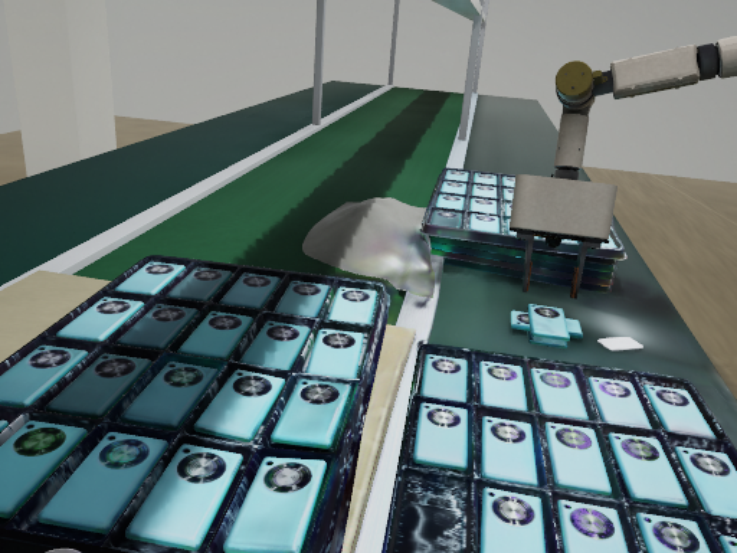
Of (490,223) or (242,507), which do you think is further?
(490,223)

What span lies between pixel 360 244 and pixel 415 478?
1.995 ft

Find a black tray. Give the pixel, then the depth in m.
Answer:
(422,516), 0.575 m

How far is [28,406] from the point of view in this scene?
56.7 cm

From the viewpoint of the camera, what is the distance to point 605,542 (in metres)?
0.552

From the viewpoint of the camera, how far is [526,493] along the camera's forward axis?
606mm

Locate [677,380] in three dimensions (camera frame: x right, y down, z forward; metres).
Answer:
(0.405, 0.137, 0.822)

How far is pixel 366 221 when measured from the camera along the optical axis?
3.952 feet

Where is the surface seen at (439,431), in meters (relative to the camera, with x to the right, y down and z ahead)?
(0.078, 0.169, 0.684)

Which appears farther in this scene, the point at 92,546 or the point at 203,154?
the point at 203,154

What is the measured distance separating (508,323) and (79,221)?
2.902 feet

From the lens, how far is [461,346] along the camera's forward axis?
2.954ft

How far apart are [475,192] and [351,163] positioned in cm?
66.7

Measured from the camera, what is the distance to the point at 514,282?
1.144 m

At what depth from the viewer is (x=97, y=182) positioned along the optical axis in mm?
1563

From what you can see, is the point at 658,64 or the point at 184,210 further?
the point at 184,210

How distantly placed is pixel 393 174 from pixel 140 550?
61.00 inches

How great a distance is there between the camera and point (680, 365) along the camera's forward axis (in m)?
0.897

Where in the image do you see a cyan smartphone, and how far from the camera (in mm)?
(279, 344), 720 mm
